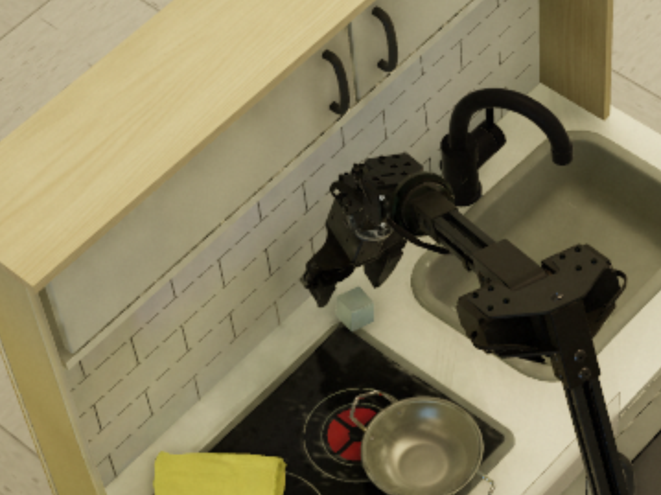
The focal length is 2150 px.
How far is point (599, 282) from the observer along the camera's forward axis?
4.712ft

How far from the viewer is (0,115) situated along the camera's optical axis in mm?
2938

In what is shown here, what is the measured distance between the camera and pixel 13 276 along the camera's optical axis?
137.0cm

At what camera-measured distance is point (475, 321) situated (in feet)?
4.672

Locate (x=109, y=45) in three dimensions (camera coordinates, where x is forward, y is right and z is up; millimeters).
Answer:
(3000, -306, 281)

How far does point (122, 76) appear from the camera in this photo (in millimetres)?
1457

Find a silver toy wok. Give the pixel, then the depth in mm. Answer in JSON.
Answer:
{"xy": [417, 448], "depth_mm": 1759}

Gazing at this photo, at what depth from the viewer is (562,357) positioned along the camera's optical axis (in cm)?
141.4

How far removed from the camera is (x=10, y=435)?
8.607 feet

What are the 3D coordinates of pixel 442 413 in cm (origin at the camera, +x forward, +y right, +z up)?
(175.8, 9.2, -13.5)

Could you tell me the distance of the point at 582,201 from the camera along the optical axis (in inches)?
78.07
